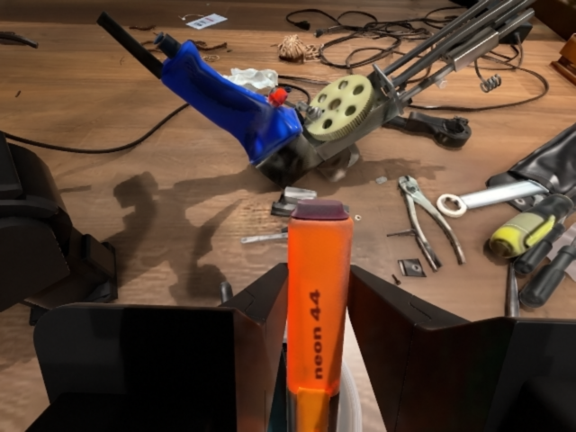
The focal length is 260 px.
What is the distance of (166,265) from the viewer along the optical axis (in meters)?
0.268

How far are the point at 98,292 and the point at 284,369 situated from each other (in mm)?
191

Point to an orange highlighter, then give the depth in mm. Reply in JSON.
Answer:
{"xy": [317, 226], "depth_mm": 89}

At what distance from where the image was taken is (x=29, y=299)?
0.657ft

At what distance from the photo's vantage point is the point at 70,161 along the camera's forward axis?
1.165ft

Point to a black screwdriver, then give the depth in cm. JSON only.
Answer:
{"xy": [549, 276], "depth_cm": 24.7}

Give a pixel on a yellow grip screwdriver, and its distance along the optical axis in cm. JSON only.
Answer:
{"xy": [511, 246], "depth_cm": 25.8}

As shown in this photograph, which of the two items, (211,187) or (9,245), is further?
(211,187)

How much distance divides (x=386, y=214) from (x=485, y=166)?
0.593ft

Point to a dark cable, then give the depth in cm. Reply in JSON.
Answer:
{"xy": [544, 80], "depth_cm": 48.2}

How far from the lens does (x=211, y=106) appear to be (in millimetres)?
243

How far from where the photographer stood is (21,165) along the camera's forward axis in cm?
16.6

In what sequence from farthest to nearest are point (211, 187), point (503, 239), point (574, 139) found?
point (574, 139)
point (211, 187)
point (503, 239)

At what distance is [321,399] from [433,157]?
366 mm

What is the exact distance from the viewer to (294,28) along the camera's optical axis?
0.638 m

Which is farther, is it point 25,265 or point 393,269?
point 393,269

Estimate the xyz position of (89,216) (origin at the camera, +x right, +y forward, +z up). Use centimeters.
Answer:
(-23.3, 30.2, -0.1)

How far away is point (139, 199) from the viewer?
318 millimetres

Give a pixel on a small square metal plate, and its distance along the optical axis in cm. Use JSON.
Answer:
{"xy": [409, 266], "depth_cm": 26.8}

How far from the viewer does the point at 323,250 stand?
91mm

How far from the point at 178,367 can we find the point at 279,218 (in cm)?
26.8

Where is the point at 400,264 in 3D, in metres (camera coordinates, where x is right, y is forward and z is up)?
(0.118, 0.269, -0.050)
